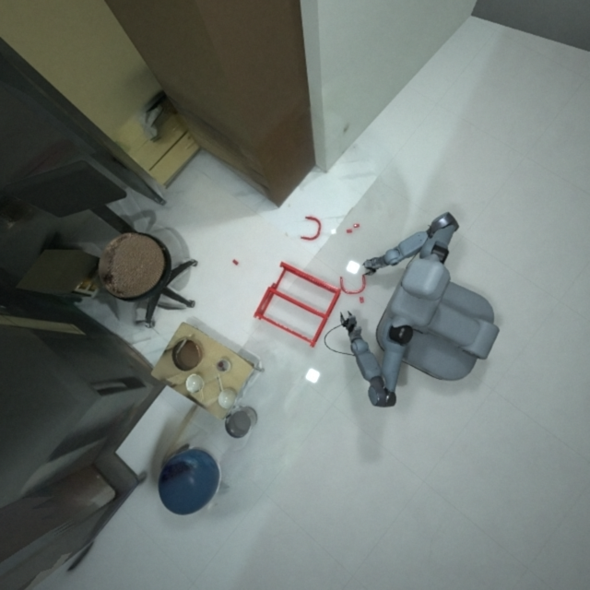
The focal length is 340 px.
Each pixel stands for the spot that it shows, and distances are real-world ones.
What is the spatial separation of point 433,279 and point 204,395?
1555 millimetres

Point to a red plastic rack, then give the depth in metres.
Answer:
[324,319], 2.224 metres

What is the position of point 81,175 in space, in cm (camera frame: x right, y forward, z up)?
(-99.6, 158.5, 55.7)

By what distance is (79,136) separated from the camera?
71.06 inches

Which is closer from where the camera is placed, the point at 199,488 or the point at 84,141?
the point at 84,141

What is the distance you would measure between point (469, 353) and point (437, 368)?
215 mm

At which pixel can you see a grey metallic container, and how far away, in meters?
[239, 427], 2.351 meters

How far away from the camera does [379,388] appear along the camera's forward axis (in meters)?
1.687

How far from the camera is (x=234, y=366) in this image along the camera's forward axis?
7.067 feet

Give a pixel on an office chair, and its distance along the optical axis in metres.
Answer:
(147, 265), 2.051 metres

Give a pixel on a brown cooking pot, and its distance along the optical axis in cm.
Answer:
(192, 357), 218.9 cm

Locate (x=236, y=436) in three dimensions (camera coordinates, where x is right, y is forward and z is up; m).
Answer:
(-0.378, 2.195, -0.914)

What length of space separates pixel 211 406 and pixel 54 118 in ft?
5.787

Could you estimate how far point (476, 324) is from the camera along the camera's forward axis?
73.40 inches

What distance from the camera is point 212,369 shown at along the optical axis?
2.167 metres

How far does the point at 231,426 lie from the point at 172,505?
554mm

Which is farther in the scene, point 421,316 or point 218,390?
point 218,390

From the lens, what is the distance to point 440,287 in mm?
1325

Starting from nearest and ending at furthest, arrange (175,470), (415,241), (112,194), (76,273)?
1. (112,194)
2. (415,241)
3. (175,470)
4. (76,273)

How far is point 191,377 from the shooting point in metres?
2.141

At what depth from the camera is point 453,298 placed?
2.074m
